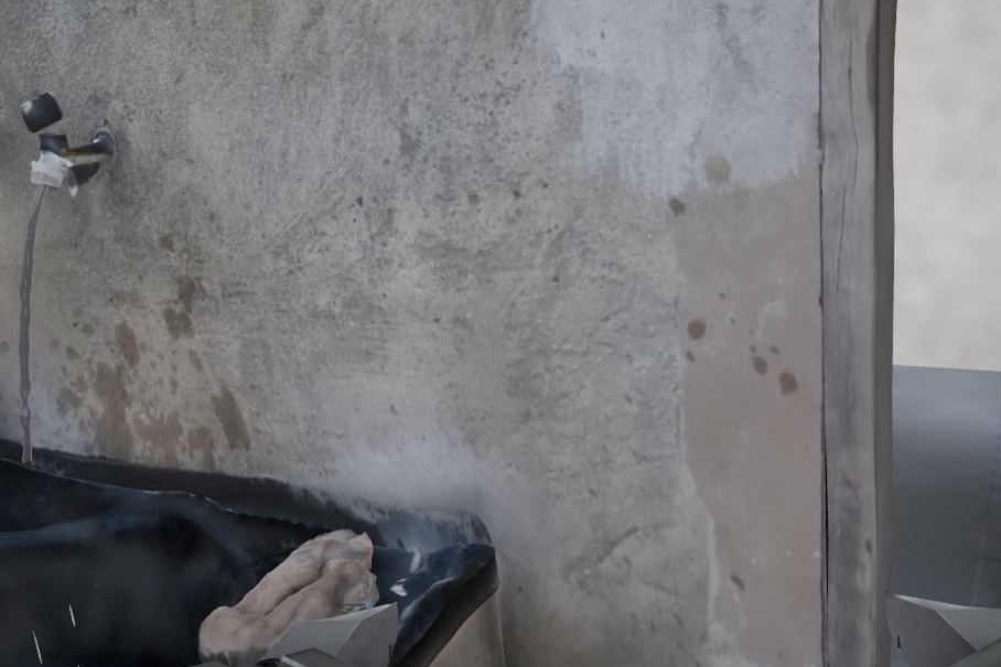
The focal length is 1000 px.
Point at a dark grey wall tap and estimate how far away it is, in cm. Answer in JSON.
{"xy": [55, 150], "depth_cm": 79.2}
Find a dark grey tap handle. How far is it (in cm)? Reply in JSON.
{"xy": [44, 108], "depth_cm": 78.0}
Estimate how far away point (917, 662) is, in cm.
19.0
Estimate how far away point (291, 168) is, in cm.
76.8
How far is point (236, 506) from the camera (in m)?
0.895
